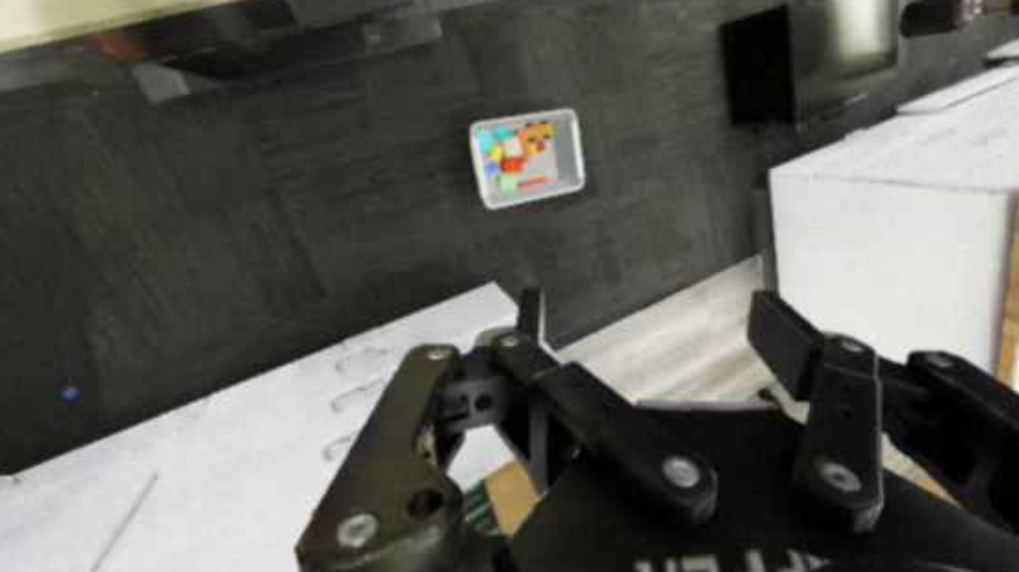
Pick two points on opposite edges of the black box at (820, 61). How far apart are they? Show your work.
Actual span ~ 38.4 cm
Endpoints: (800, 0), (835, 108)
Span in the image = sqrt((835 - 800)**2 + (108 - 0)**2) = 114 px
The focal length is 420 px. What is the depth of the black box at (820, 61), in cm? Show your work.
Depth = focal length * actual span / span in the image = 420 * 38.4 / 114 = 141.5 cm
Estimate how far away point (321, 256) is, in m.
1.185
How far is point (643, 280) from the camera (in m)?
1.654
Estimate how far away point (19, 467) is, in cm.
102.6
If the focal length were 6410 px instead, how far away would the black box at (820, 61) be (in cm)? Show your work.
Depth = focal length * actual span / span in the image = 6410 * 38.4 / 114 = 2159.2 cm
